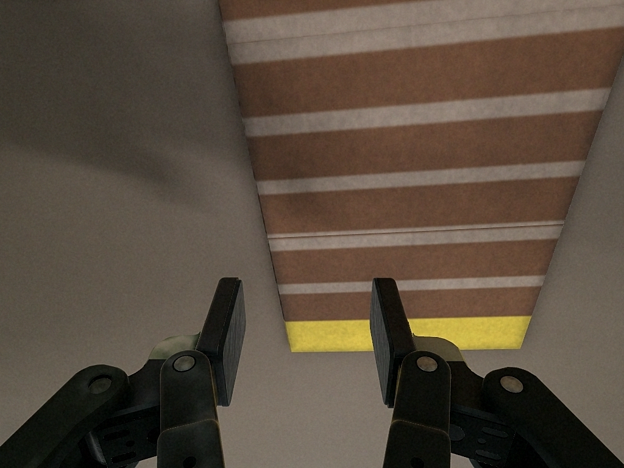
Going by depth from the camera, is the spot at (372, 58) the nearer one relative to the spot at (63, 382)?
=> yes
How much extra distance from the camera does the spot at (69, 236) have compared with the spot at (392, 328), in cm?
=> about 8.2 cm
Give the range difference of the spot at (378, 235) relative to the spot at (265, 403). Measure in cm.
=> about -8.6 cm
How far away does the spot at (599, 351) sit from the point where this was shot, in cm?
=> about 22.1 cm
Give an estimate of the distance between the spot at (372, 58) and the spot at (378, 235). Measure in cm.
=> about 7.2 cm
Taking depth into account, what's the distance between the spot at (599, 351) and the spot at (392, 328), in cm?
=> about 16.4 cm
